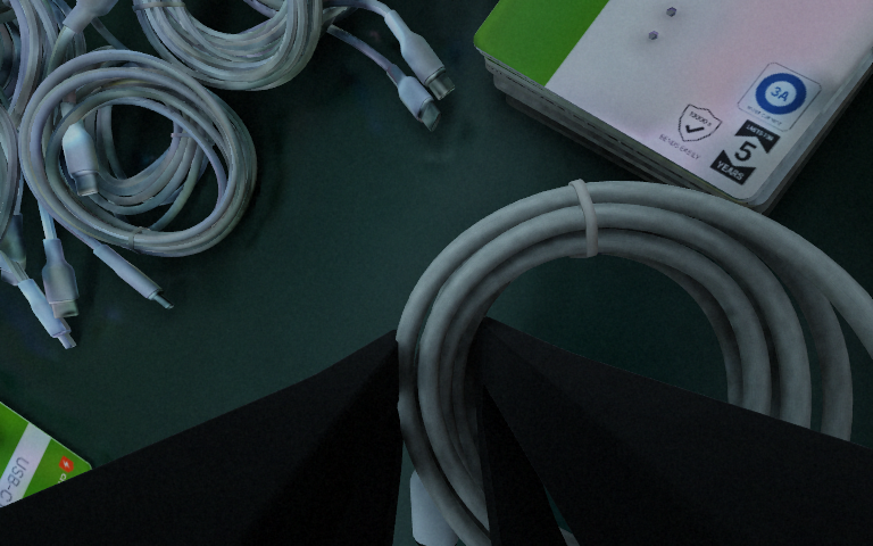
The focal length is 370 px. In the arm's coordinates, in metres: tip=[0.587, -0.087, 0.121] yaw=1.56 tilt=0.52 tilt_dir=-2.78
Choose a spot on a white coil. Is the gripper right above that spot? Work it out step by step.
White coil: pixel (90, 228)
Going straight down, the gripper lands at: (473, 332)
Gap right in the picture ≈ -0.153 m
Gap up in the picture ≈ 0.041 m
Picture right, in the arm's axes = (cos(yaw), sin(yaw)) = (cos(1.56), sin(1.56)) = (0.011, 1.000)
Picture up, in the arm's axes = (-sin(yaw), cos(yaw)) = (-1.000, 0.011)
Move = gap right × picture right + gap up × picture up = -0.153 × (0.011, 1.000) + 0.041 × (-1.000, 0.011) = (-0.043, -0.153) m
Goal = tip + move = (0.587, -0.087) + (-0.043, -0.153) = (0.544, -0.240) m
Length of the move = √((-0.043)² + (-0.153)²) = 0.159 m
Lined up (within 0.02 m)? 0.159 ≥ 0.02, so no
